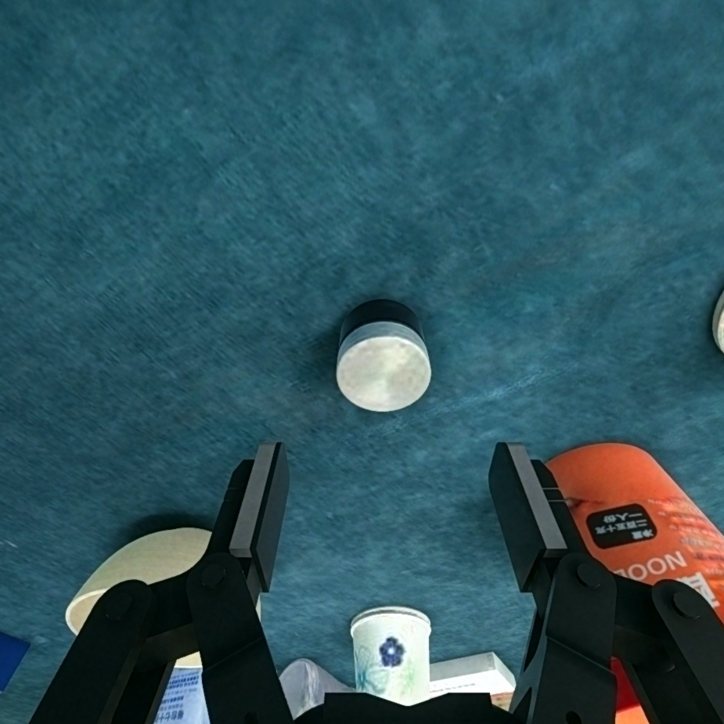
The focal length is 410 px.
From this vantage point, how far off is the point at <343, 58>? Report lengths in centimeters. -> It's 13.8 centimetres away.
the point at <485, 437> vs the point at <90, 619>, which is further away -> The point at <485, 437> is the farther one.
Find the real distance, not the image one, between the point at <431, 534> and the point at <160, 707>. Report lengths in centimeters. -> Approximately 31.2 centimetres.
